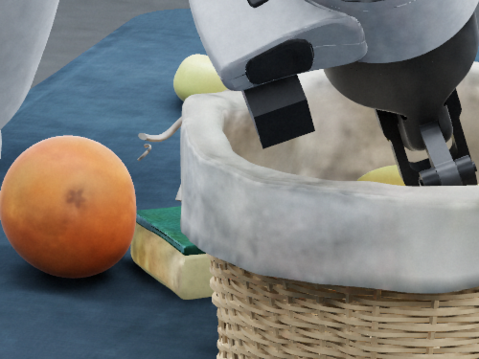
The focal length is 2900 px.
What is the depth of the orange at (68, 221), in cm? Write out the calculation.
Actual span ≈ 7.6 cm
Opposite edges: (68, 136), (68, 277)
Apparent span = 277 − 136 = 141 px
Depth = focal length × actual span / apparent span = 2900 × 7.6 / 141 = 156.3 cm
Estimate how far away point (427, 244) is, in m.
1.311
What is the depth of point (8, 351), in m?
1.452
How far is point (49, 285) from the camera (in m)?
1.553
